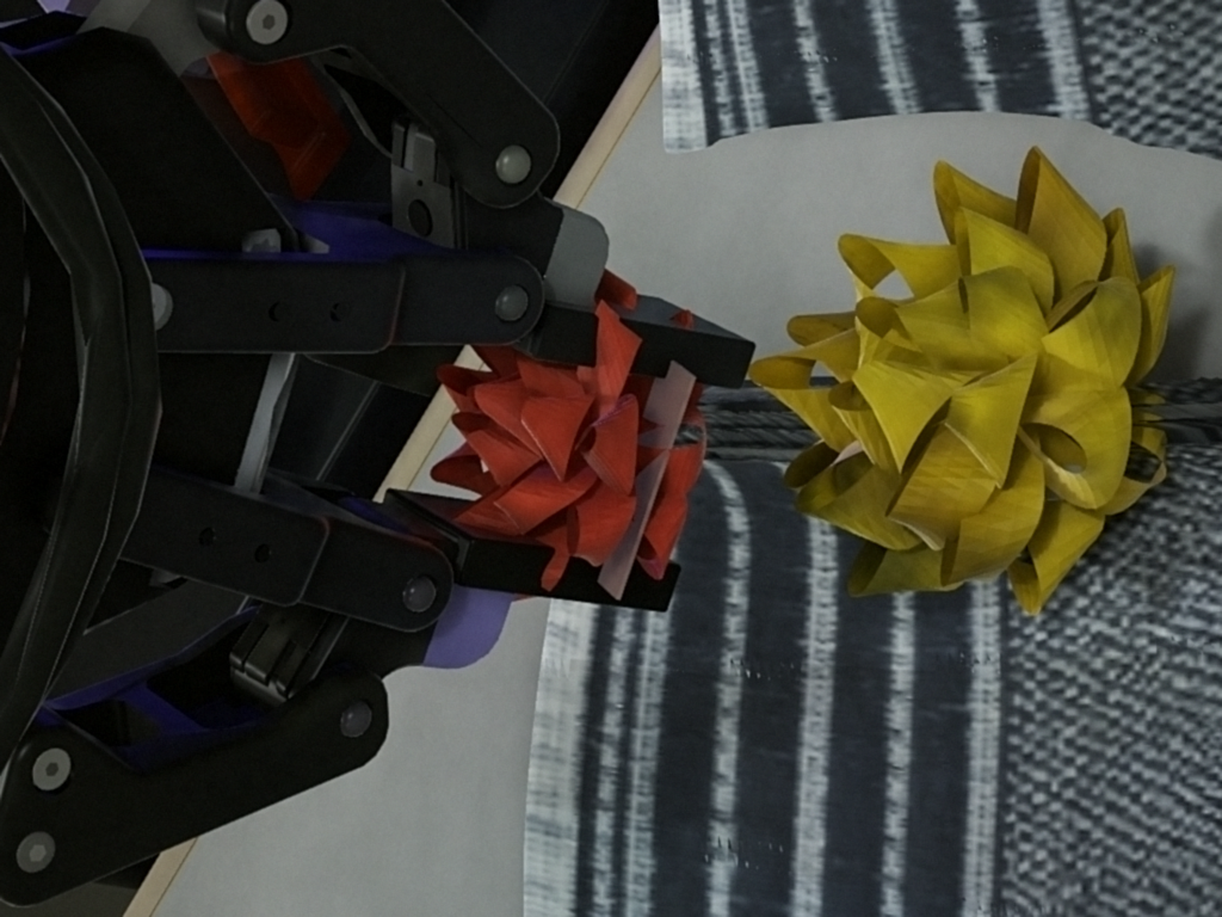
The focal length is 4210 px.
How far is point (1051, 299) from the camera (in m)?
0.63
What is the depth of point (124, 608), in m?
0.53
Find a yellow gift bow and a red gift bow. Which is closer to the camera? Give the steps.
Yellow gift bow: pixel (915, 453), depth ≈ 64.2 cm
Red gift bow: pixel (568, 449), depth ≈ 55.6 cm
Compare the depths: 55.6 < 64.2
Closer to the camera: red gift bow
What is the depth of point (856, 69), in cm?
72.5
